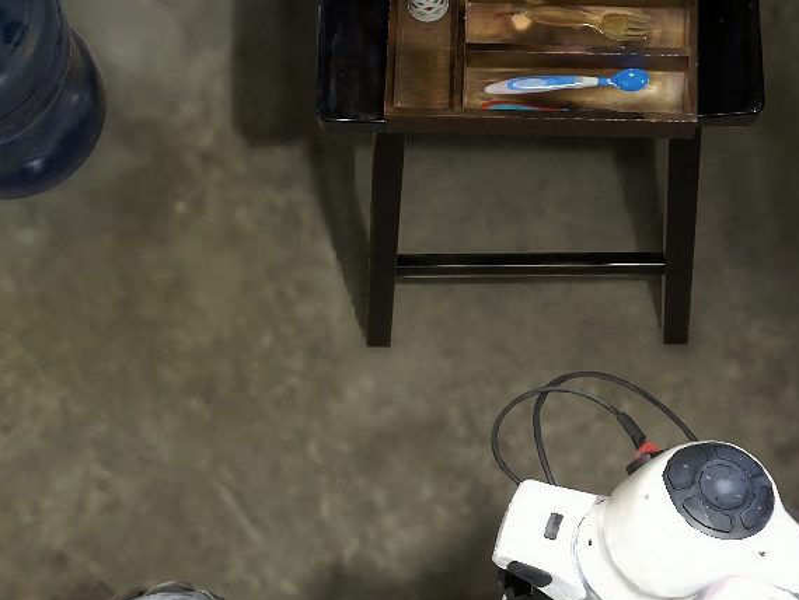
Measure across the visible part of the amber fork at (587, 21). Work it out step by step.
Real span ≈ 12.6 cm
Edges: (525, 11), (647, 31)
Span in the image = √((647 - 525)² + (31 - 11)²) = 124 px
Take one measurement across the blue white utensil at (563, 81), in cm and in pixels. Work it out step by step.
Real span ≈ 15.6 cm
Edges: (493, 83), (648, 79)
Span in the image = √((648 - 493)² + (83 - 79)²) = 155 px
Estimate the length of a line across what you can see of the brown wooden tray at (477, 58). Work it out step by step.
Real span ≈ 30.8 cm
Edges: (386, 69), (697, 69)
Span in the image = 697 - 386 = 311 px
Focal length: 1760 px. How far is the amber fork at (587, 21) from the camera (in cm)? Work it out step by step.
Distance = focal length × real span / span in the image = 1760 × 12.6 / 124 = 178.8 cm
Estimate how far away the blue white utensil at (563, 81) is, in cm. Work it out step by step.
Distance = focal length × real span / span in the image = 1760 × 15.6 / 155 = 177.1 cm
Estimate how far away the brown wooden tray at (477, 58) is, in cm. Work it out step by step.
Distance = focal length × real span / span in the image = 1760 × 30.8 / 311 = 174.3 cm
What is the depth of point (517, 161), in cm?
248.9
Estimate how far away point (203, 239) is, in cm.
248.6
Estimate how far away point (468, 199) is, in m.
2.481
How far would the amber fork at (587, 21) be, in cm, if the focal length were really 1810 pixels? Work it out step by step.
Distance = focal length × real span / span in the image = 1810 × 12.6 / 124 = 183.9 cm
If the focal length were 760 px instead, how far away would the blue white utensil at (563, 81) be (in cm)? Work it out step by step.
Distance = focal length × real span / span in the image = 760 × 15.6 / 155 = 76.5 cm
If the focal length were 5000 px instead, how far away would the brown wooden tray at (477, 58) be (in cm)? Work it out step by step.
Distance = focal length × real span / span in the image = 5000 × 30.8 / 311 = 495.2 cm
